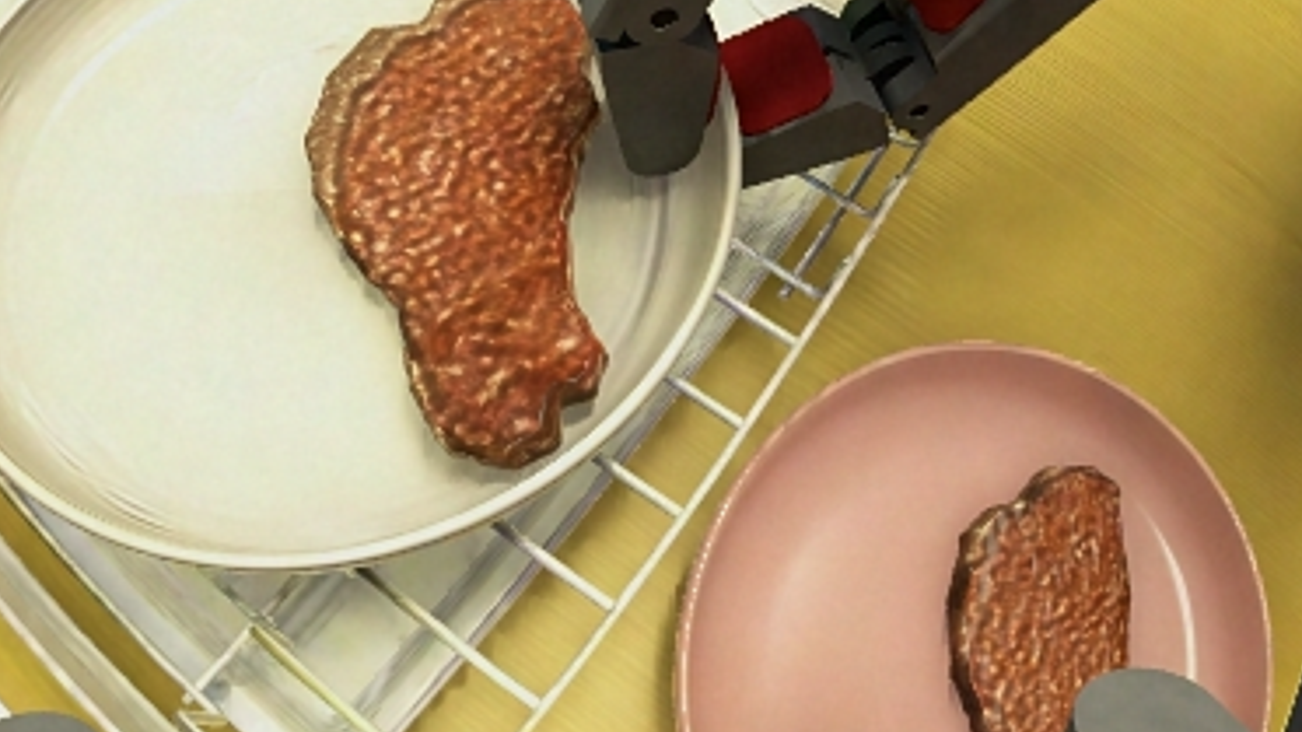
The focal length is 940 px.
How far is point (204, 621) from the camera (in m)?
0.255
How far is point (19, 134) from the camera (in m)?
0.243
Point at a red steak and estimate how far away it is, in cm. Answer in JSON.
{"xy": [488, 337], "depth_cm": 20.2}
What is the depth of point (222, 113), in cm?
25.5
